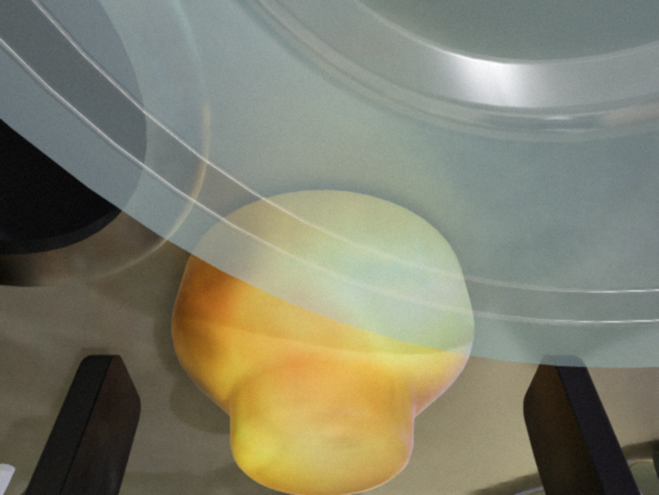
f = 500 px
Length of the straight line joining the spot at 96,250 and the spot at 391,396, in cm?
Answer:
Straight line: 7.5 centimeters.
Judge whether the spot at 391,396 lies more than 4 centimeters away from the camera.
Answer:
yes
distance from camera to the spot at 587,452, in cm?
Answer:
8.5 centimeters from the camera.
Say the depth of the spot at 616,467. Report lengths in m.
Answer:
About 0.083 meters from the camera.
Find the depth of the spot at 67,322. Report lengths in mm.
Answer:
136 millimeters or so.
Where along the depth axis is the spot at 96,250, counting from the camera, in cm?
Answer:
About 11.7 centimeters.
